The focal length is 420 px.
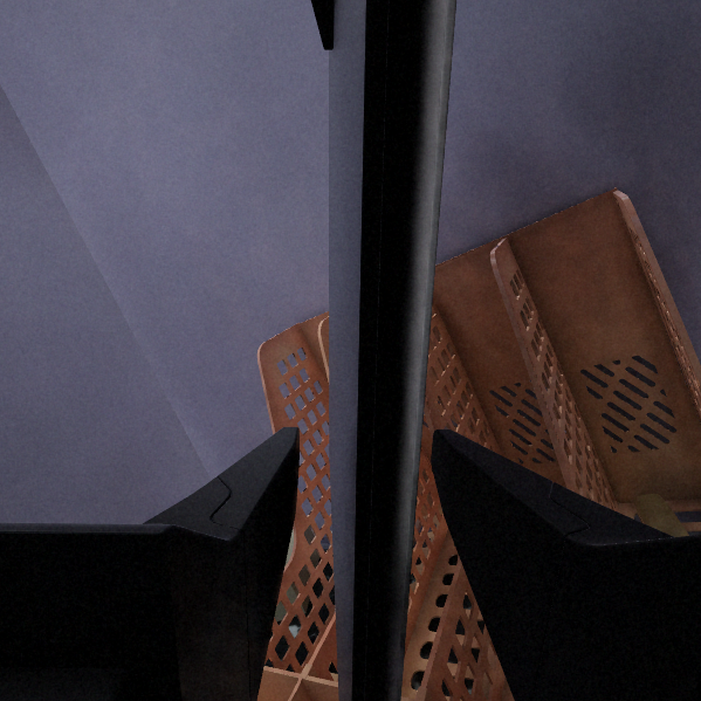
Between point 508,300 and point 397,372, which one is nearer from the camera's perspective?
point 397,372

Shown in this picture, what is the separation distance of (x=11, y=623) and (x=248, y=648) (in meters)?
0.037

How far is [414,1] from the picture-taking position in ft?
0.227

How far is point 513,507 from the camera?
0.073 meters

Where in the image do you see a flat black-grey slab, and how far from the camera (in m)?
(369, 406), 0.072 m

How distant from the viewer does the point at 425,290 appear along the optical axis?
0.062 m

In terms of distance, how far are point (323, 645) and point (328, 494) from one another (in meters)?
0.173

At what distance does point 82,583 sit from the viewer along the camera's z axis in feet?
0.118

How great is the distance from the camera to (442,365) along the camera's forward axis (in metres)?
0.381

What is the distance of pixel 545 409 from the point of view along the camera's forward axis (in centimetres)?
28.4

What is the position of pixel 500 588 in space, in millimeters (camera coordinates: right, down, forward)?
(26, 42, 78)

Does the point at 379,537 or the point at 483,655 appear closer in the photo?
the point at 379,537

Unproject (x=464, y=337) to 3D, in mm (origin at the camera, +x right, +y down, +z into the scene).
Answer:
(109, -13, 417)

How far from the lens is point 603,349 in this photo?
0.370m

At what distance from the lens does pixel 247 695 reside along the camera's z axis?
0.213ft

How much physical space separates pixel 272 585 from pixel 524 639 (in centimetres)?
4.3

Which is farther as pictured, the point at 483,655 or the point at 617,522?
the point at 483,655

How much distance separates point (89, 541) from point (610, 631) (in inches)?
2.32
